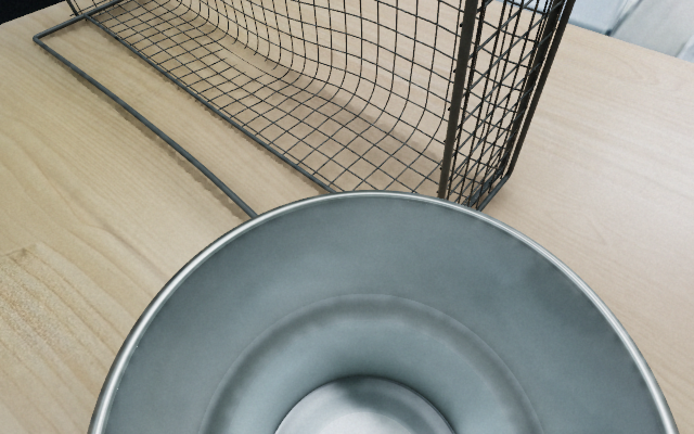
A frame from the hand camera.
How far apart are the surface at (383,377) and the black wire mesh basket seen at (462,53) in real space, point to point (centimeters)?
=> 10.1 cm
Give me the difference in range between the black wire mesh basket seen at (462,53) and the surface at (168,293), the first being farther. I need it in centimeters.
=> 3.8 cm
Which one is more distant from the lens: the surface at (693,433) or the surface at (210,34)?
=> The surface at (210,34)
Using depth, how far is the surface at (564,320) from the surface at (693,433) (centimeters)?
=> 14.3 cm
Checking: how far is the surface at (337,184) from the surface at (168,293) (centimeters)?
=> 17.7 cm
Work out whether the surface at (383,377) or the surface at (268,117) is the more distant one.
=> The surface at (268,117)
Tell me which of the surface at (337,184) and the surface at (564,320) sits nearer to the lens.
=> The surface at (564,320)
